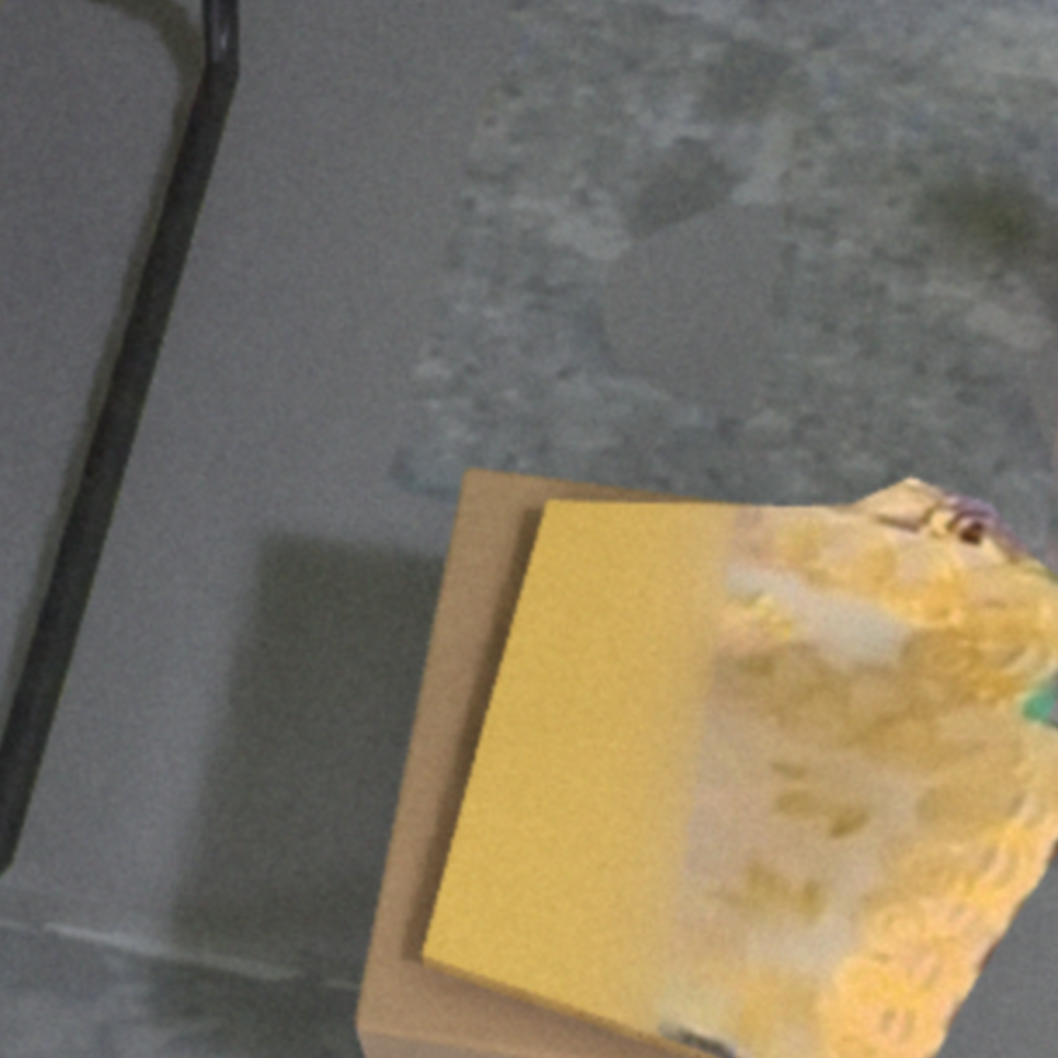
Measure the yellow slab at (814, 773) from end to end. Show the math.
Real span ≈ 12.3 cm
Edges: (499, 668), (1057, 854)
Apparent span = √((1057 - 499)² + (854 - 668)²) = 588 px
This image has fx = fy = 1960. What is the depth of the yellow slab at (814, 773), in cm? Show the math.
Depth = focal length × real span / apparent span = 1960 × 12.3 / 588 = 41.0 cm
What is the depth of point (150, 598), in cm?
53.7
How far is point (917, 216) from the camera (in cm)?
59.0
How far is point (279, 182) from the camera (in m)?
0.601
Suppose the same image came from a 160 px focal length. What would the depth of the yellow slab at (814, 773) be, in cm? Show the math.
Depth = focal length × real span / apparent span = 160 × 12.3 / 588 = 3.3 cm
